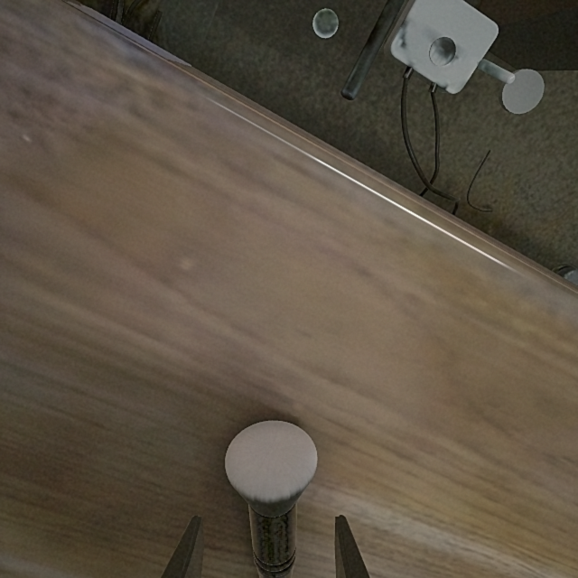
Prompt: What's the 3D distance the makeup brush @ 278,477 to pixel 75,65?
Response: 13.1 centimetres

Prompt: What's the 3D distance pixel 507,331 to pixel 108,13?
Response: 97.8 centimetres

Prompt: What's the 3D distance pixel 130,572 to pixel 454,184?
Response: 97.3 centimetres

Prompt: What's the 3D distance pixel 239,154 to pixel 250,192?
Response: 1.1 centimetres

Prompt: the camera and pixel 130,572 more than 39 centimetres apart? (Y/N)
Response: N

Prompt: Compared with the makeup brush @ 278,477, is pixel 75,65 farther from the camera? (Y/N)
Response: N

